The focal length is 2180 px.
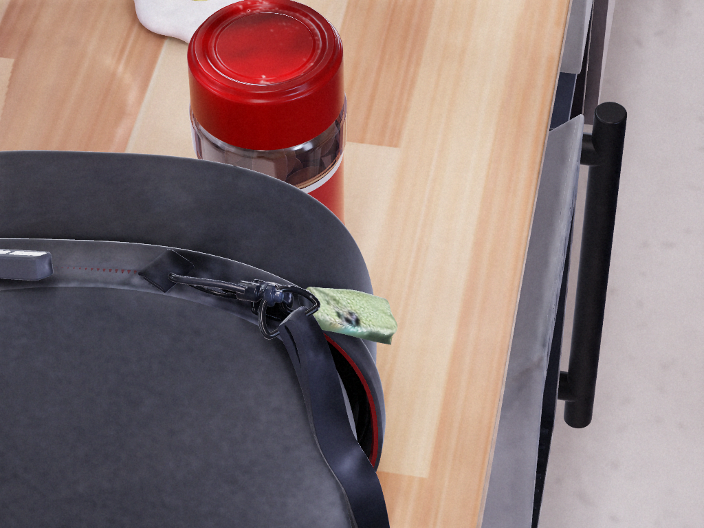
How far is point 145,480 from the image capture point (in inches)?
21.29

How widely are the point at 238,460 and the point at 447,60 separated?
25.0 cm

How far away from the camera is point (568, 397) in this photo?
3.412 feet

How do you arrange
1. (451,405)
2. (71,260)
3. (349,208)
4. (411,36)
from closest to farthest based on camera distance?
1. (71,260)
2. (451,405)
3. (349,208)
4. (411,36)

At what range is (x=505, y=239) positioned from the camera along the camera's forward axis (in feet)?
2.27

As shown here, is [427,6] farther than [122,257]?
Yes

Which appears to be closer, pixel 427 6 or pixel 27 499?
pixel 27 499

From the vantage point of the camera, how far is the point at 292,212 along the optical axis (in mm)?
559

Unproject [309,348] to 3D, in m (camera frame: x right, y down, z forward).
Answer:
(-0.010, 0.020, 0.518)

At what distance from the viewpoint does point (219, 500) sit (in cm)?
54.2

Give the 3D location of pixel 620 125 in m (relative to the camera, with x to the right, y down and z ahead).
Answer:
(0.112, -0.058, 0.907)

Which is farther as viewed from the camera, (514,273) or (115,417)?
(514,273)

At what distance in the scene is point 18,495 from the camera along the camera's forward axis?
1.793 ft

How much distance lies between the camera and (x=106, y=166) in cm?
56.0

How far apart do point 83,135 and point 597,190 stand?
0.29 meters

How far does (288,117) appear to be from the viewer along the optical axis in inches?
23.31

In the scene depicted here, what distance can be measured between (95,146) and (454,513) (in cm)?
18.7

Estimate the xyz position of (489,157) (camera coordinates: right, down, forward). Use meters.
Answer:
(0.045, -0.035, 0.715)

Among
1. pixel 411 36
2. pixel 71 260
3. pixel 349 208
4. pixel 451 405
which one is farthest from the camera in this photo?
pixel 411 36

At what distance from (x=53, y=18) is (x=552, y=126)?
0.51 metres

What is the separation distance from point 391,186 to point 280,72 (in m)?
0.12

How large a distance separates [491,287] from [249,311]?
16.6 centimetres

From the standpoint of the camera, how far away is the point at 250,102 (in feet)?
1.93
